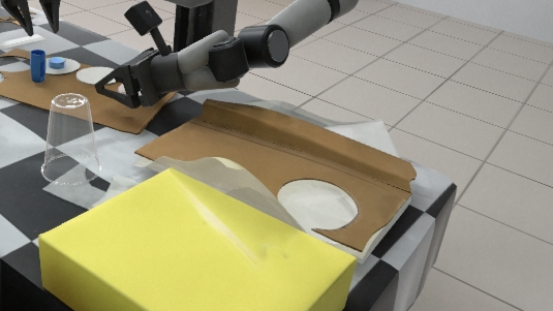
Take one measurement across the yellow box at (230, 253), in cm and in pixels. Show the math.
Actual size ~ 28.9 cm
Endpoints: (39, 253), (346, 253)
Apparent size = 346 - 39 = 307 px
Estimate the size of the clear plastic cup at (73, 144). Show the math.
Actual size ~ 11.1 cm
Endpoints: (68, 185), (81, 95)
Apparent size = sqrt((81 - 68)**2 + (185 - 95)**2) = 91 px
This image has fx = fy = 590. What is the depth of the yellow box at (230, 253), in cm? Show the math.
Depth = focal length * actual size / apparent size = 590 * 28.9 / 307 = 55.5 cm
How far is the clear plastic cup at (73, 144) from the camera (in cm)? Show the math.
Depth = focal length * actual size / apparent size = 590 * 11.1 / 91 = 72.0 cm
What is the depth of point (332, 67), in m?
2.39
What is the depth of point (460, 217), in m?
1.52
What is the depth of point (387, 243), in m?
0.68
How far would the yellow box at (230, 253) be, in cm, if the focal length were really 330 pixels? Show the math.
Depth = focal length * actual size / apparent size = 330 * 28.9 / 307 = 31.1 cm
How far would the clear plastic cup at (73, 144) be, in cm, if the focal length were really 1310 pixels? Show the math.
Depth = focal length * actual size / apparent size = 1310 * 11.1 / 91 = 159.8 cm
